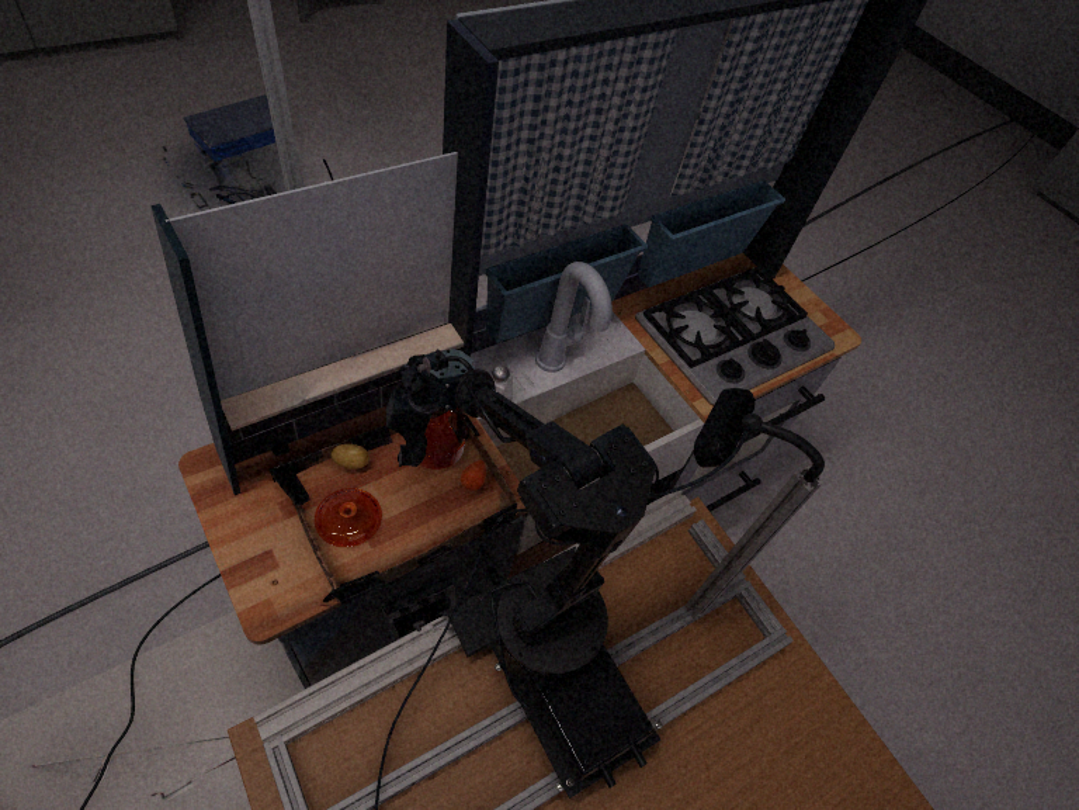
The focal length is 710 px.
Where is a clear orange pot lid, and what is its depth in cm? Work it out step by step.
Position in the image: (349, 515)
Endpoints: (314, 517), (381, 517)
Size in pixels = 381 - 314 = 67 px
Actual size ~ 8.4 cm
Depth = focal length * actual size / size in pixels = 710 * 8.4 / 67 = 89.0 cm
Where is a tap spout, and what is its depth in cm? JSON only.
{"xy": [559, 315], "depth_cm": 103.6}
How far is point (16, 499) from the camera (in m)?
1.419
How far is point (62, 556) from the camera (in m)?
1.366
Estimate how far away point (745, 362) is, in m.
1.178
